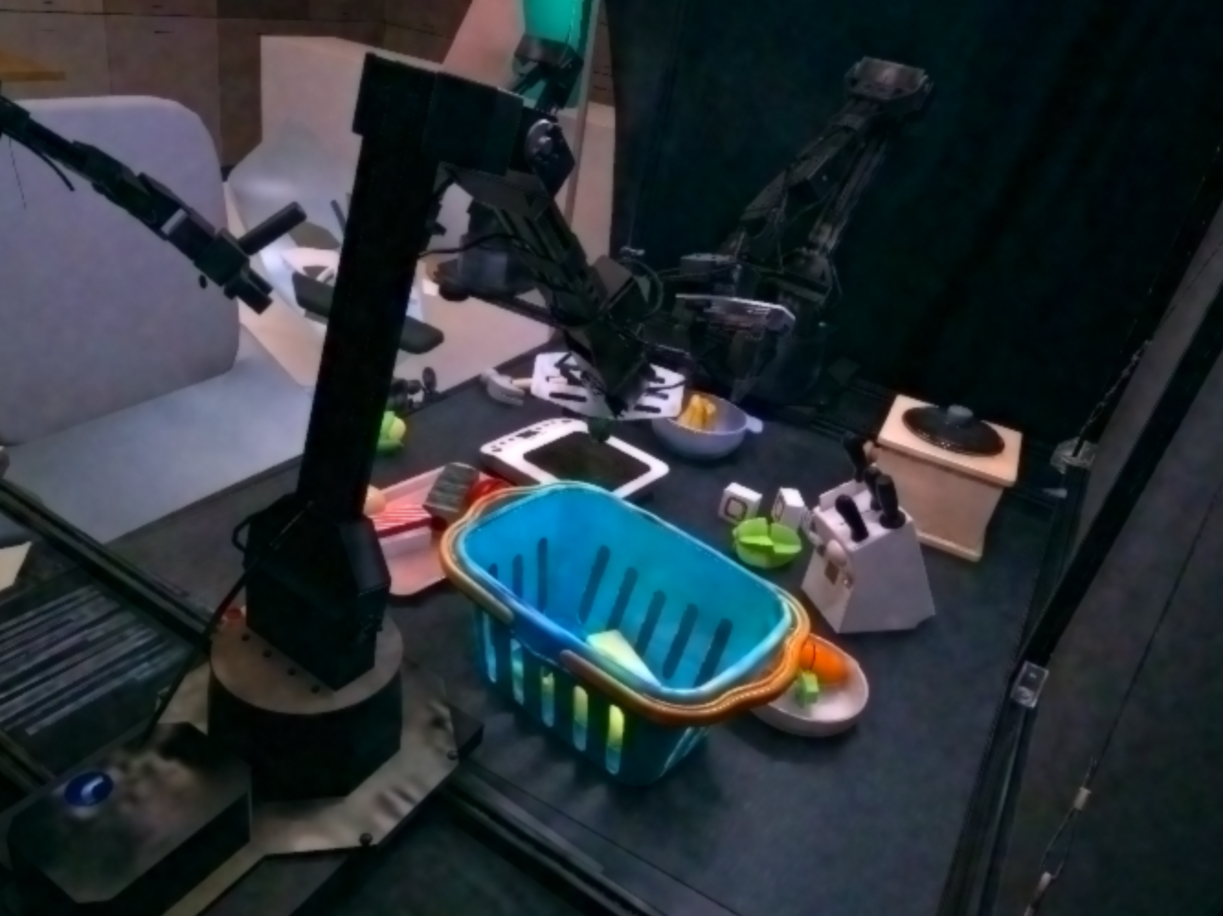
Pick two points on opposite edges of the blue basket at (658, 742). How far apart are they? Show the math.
Physical size ~ 19.4 cm
Opposite edges: (536, 719), (677, 527)
Size in pixels = sqrt((677 - 536)**2 + (719 - 527)**2) = 238 px
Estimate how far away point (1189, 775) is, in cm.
35.9
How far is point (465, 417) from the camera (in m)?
1.164
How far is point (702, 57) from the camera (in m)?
1.382
